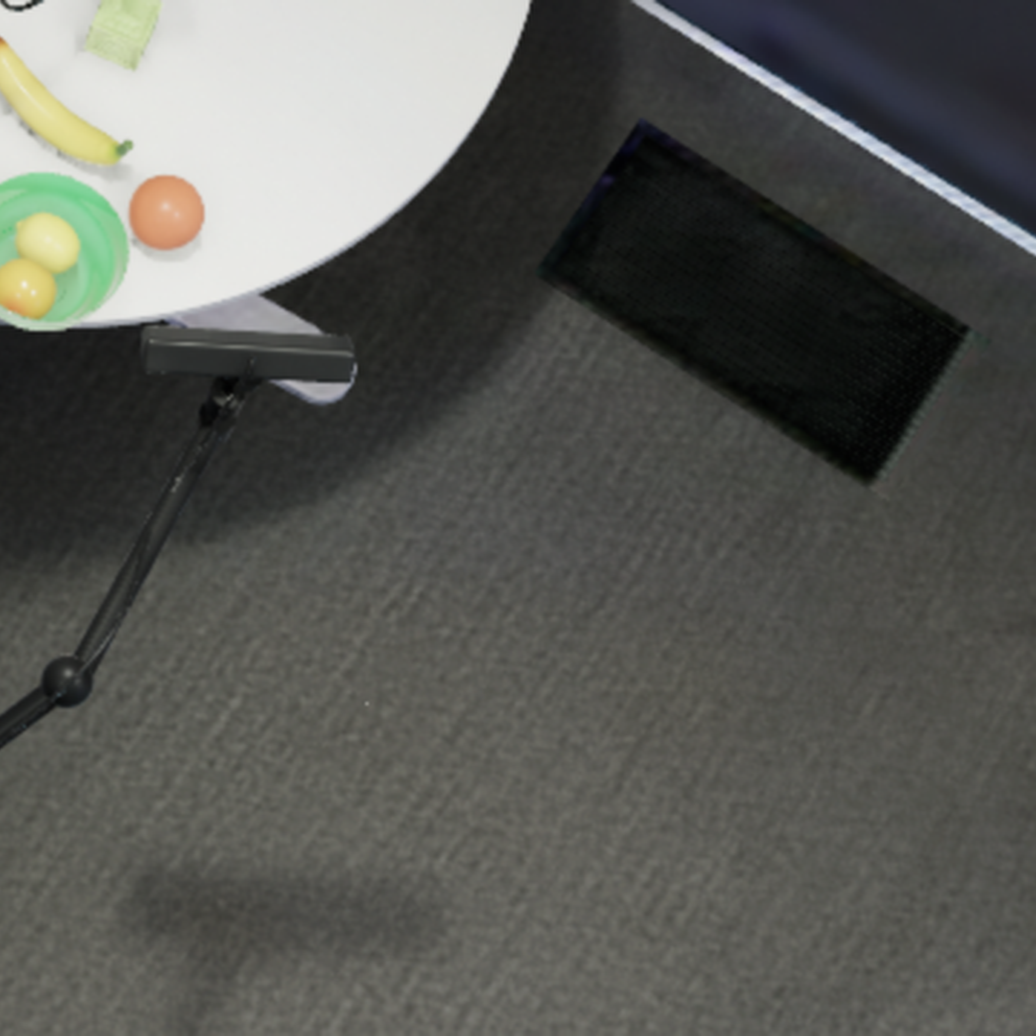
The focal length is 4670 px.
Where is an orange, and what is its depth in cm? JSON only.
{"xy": [179, 214], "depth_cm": 433.6}
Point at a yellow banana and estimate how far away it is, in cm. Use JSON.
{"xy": [38, 110], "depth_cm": 438.4}
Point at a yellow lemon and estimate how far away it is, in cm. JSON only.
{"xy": [56, 237], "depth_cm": 431.9}
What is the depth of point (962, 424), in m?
5.292
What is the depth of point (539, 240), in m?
5.291
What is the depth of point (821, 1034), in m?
5.006
